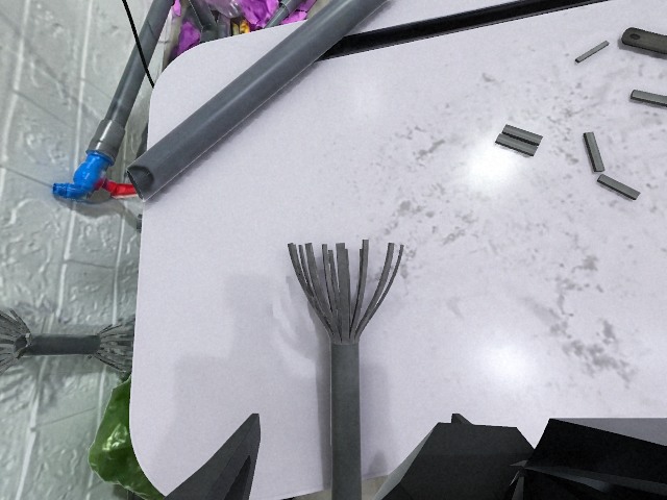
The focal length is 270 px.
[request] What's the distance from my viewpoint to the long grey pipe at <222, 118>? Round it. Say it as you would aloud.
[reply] Twenty-two centimetres.
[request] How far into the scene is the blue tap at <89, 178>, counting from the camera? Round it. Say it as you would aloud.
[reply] Thirty-seven centimetres.
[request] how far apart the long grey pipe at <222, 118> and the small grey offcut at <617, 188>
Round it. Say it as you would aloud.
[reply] Thirty centimetres.
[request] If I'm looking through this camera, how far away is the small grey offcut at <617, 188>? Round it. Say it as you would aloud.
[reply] Nineteen centimetres.
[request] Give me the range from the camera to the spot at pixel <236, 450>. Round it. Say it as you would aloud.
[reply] Nine centimetres.
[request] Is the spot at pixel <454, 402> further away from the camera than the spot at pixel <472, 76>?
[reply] No.
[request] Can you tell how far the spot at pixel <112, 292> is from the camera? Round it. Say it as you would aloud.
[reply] Forty-two centimetres.
